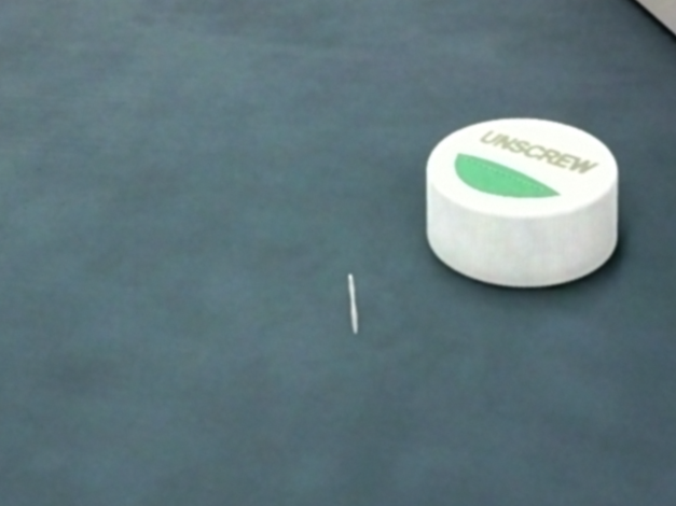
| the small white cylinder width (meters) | 0.030 |
